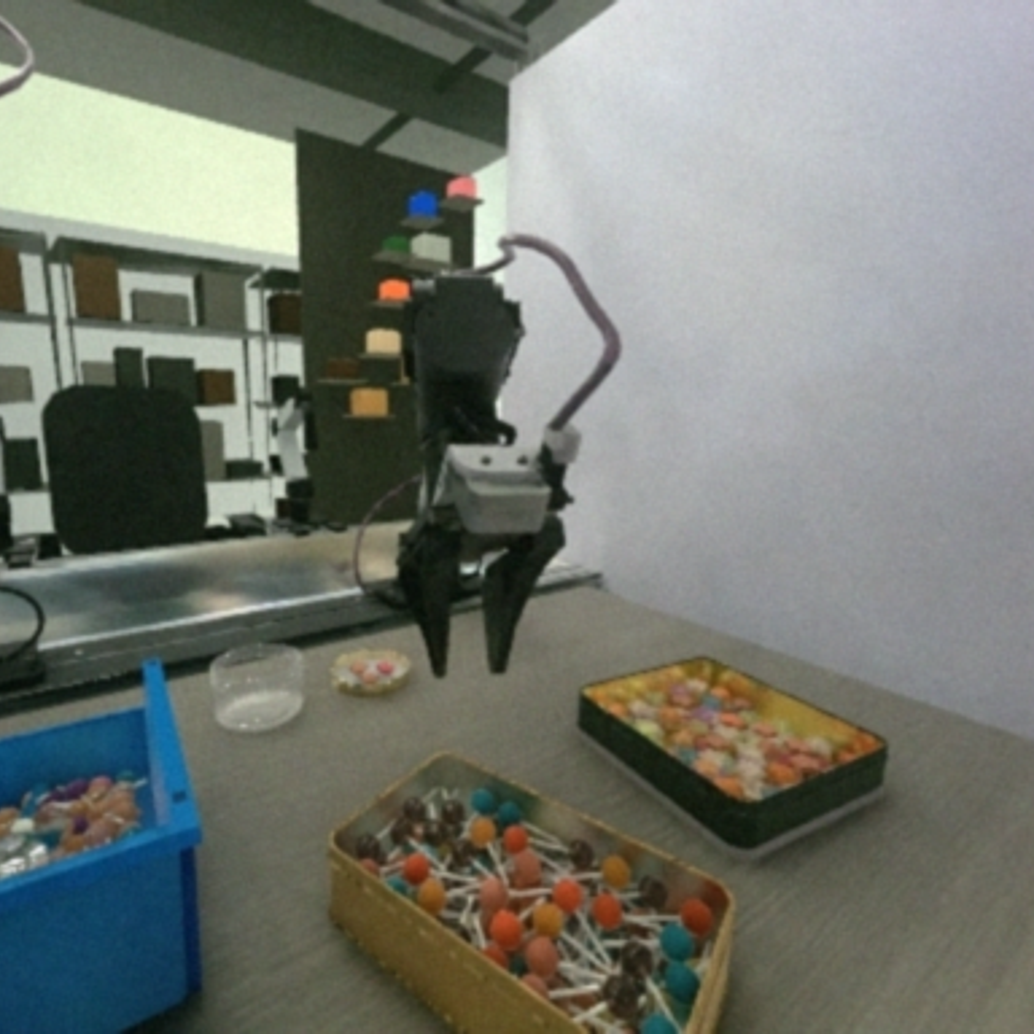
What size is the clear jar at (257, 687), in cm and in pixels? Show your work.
True span ~ 7.7 cm
Opposite edges: (212, 691), (301, 684)
Apparent span = sqrt((301 - 212)**2 + (691 - 684)**2) = 89 px
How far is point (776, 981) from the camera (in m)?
0.290
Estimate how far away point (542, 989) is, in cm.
24.7
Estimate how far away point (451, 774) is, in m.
0.401
